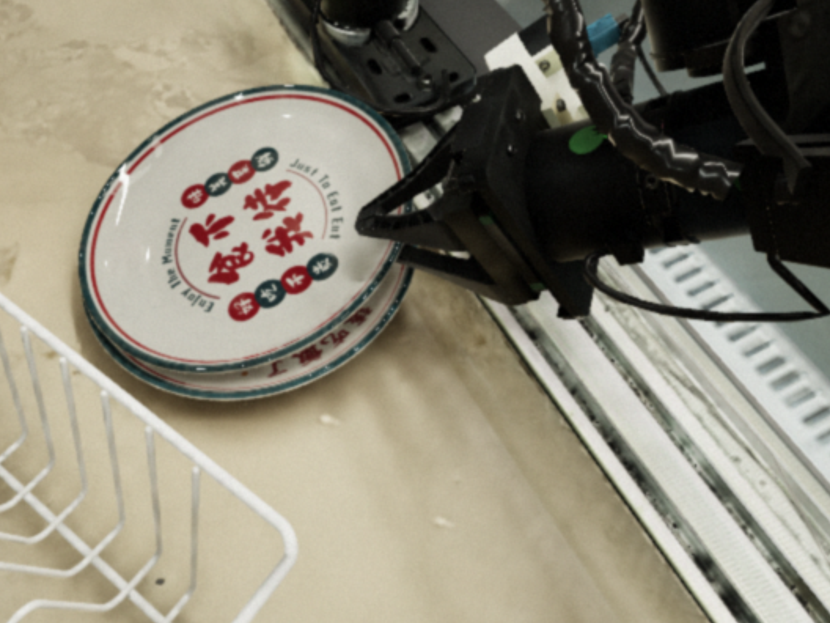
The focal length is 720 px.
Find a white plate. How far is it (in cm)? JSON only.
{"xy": [288, 170], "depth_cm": 44.3}
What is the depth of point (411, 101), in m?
0.470
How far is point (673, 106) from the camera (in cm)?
26.2
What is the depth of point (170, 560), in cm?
36.2
